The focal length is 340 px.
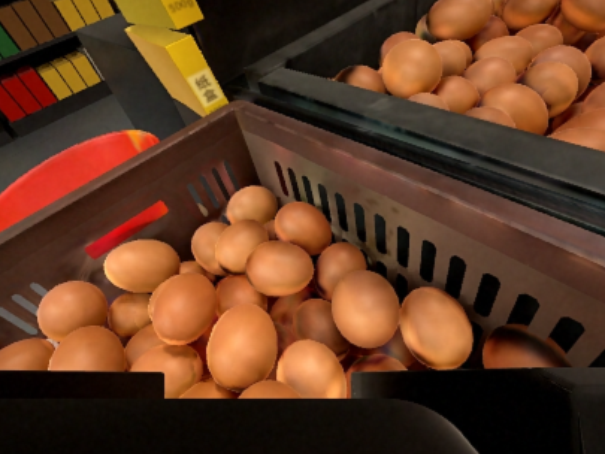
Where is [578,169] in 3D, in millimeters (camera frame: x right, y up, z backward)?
(124, 26, -152)

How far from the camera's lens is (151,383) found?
85 millimetres

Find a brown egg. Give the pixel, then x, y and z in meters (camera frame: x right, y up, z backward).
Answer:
[357,296], at (0.032, -0.041, -0.198)

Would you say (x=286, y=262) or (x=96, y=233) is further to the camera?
(x=96, y=233)

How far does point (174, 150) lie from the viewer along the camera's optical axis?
0.27m

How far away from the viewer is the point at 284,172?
286 millimetres

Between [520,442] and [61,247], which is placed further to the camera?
[61,247]

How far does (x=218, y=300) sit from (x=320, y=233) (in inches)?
3.50

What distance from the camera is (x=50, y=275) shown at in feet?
0.82

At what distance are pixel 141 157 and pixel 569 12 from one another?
38.4 cm

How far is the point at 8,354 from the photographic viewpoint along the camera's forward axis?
23.3 centimetres

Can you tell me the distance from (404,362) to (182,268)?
0.20 meters

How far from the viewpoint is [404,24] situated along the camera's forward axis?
1.306 ft

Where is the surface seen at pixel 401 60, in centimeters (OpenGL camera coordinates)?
(7.1, 12.0, -24.0)

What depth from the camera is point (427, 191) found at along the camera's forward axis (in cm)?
17.4

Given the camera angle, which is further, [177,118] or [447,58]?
[177,118]

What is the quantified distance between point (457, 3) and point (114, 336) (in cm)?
39.6

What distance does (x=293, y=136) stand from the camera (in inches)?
9.48
